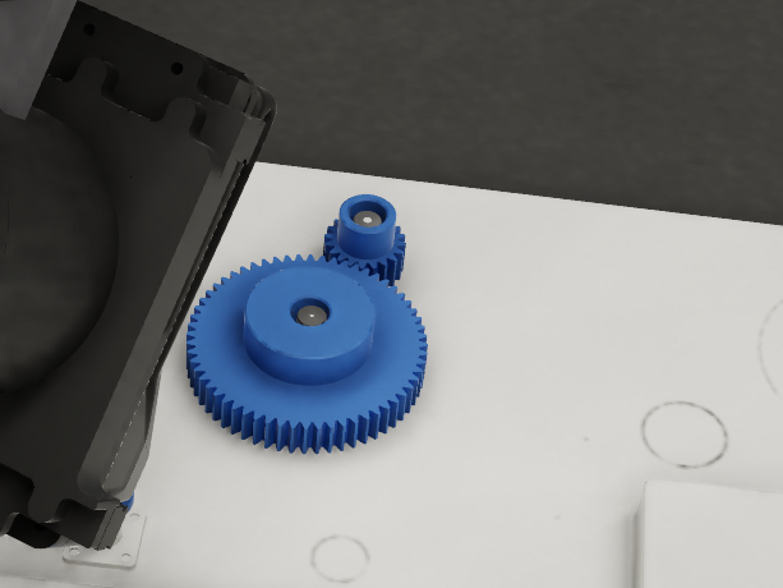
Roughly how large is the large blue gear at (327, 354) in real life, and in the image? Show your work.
Actual size ≈ 6.2 cm
Endpoints: (186, 354), (427, 354)
Size in the image = 427 − 186 = 241 px
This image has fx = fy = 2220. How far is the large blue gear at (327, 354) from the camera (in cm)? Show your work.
Depth = focal length × actual size / size in the image = 2220 × 6.2 / 241 = 57.1 cm
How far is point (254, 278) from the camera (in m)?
0.592
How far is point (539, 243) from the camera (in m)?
0.628
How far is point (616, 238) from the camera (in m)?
0.633
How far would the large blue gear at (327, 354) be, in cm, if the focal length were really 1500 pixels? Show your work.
Depth = focal length × actual size / size in the image = 1500 × 6.2 / 241 = 38.6 cm
